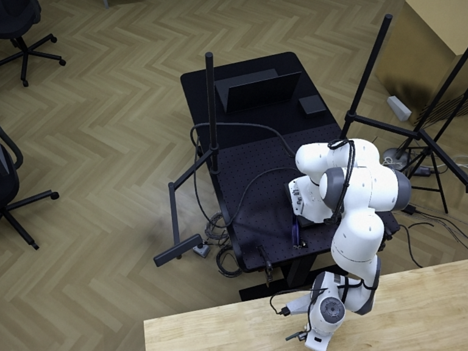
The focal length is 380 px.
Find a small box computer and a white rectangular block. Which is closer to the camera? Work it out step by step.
Small box computer: at (312, 111), depth ≈ 186.9 cm
White rectangular block: at (404, 114), depth ≈ 273.2 cm
Compare the depths: 186.9 < 273.2
Answer: small box computer
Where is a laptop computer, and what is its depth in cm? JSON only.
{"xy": [273, 85], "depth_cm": 178.7}
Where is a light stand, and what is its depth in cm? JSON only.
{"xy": [426, 150], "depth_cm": 214.2}
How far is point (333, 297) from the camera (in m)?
1.10
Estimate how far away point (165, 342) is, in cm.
140.2
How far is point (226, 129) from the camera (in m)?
1.89
